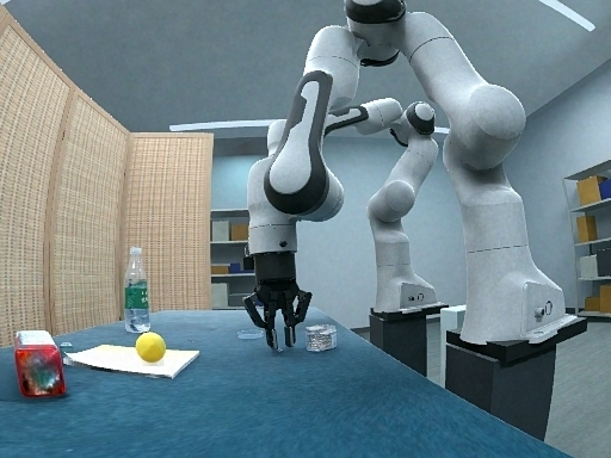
Q1. depth of the clear water bottle at column 131, row 278
No need to be exact.
A1. 69 centimeters

Q2. Depth estimate for the spot at column 555, row 290, please. No need to be exact.
A2. 37 centimeters

Q3. Along the optical axis, what's the offset from the spot at column 254, row 196 to the spot at column 5, row 144? No need to be exact.
A3. 8 centimeters

